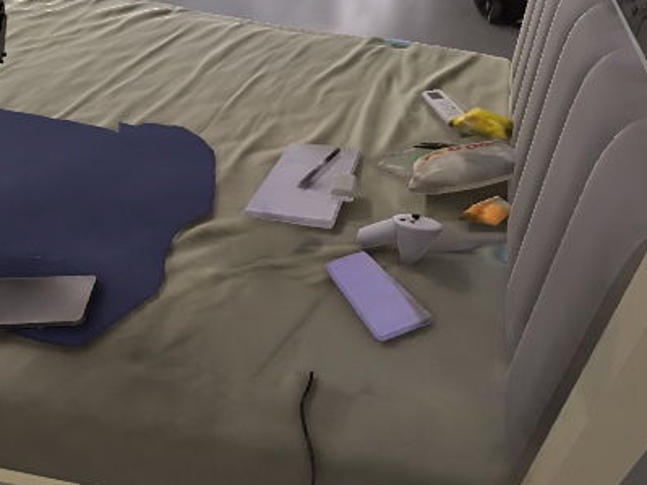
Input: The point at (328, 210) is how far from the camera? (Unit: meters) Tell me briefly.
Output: Around 0.883 metres.
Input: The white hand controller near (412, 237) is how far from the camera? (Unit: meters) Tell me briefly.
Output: Around 0.777 metres.
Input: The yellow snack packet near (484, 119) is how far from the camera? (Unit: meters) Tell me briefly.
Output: Around 1.061 metres.
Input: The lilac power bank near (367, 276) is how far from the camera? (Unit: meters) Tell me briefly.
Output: Around 0.779 metres.
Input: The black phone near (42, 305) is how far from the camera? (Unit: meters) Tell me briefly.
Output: Around 0.729 metres.
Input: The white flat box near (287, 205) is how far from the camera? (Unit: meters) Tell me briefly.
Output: Around 0.895 metres.
